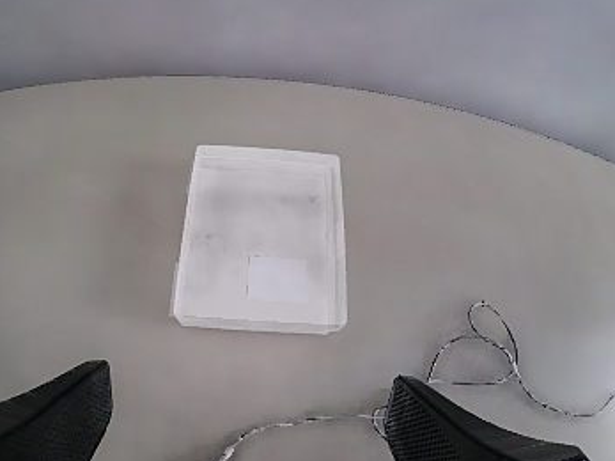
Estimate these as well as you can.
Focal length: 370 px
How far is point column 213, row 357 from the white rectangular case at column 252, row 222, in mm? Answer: 78 millimetres or so.
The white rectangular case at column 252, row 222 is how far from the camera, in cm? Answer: The depth is 20.2 centimetres.
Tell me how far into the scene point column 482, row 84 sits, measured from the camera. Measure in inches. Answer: About 11.5 inches from the camera.
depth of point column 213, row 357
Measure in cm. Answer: About 19.2 centimetres.
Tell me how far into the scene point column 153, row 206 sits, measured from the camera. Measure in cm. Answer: 22.5 centimetres.
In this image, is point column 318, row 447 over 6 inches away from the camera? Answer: Yes.
